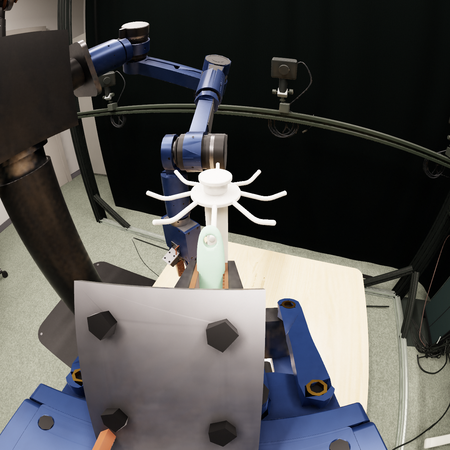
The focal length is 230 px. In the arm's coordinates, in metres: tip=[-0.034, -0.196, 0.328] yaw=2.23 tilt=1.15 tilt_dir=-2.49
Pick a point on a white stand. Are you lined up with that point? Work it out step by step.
White stand: at (212, 199)
Where the gripper would land if lowered vertically: (219, 390)
Error right in the picture ≈ -0.001 m
Error up in the picture ≈ 0.051 m
Picture right, in the arm's axes = (cos(yaw), sin(yaw)) = (cos(2.23), sin(2.23)) = (-0.612, 0.790)
Picture up, in the arm's axes = (-sin(yaw), cos(yaw)) = (-0.790, -0.612)
Move = error right · picture right + error up · picture up = -0.001 · (-0.612, 0.790) + 0.051 · (-0.790, -0.612) = (-0.040, -0.032) m
Goal = tip + move = (-0.034, -0.196) + (-0.040, -0.032) = (-0.074, -0.228) m
Length of the move = √((-0.040)² + (-0.032)²) = 0.051 m
Lined up (within 0.02 m)? 0.051 ≥ 0.02, so no
